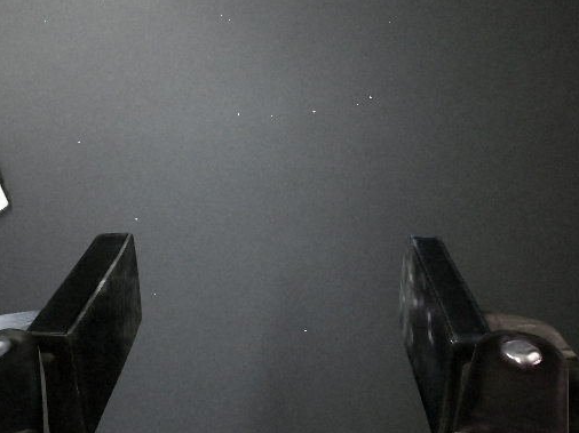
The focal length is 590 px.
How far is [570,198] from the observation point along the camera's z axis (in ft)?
0.642

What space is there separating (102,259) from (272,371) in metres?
0.100

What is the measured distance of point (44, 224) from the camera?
0.215 meters

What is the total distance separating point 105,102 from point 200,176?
0.160 ft

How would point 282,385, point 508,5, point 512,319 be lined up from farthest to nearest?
point 508,5 → point 282,385 → point 512,319

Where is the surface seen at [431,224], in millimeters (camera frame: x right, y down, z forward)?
(48, 3, 199)

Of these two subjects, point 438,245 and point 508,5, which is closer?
point 438,245

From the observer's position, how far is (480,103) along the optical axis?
0.207 meters

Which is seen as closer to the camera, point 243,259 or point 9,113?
point 243,259

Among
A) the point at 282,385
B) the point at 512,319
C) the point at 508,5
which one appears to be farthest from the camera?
the point at 508,5

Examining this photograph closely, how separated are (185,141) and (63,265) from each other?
0.063 metres

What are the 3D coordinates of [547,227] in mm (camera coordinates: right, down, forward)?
(85, 4, 194)

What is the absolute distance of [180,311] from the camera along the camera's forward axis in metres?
0.202

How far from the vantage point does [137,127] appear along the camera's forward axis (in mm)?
219

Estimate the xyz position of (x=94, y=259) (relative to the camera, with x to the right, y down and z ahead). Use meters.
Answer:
(-0.036, 0.008, 0.109)

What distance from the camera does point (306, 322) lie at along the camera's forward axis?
196 mm

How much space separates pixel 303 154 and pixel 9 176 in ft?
0.363

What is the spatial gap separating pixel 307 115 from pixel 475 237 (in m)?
0.072

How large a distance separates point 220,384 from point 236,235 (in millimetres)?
50

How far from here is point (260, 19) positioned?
0.224 meters

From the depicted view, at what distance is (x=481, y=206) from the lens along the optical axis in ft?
0.651

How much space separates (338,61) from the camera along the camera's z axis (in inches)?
8.51
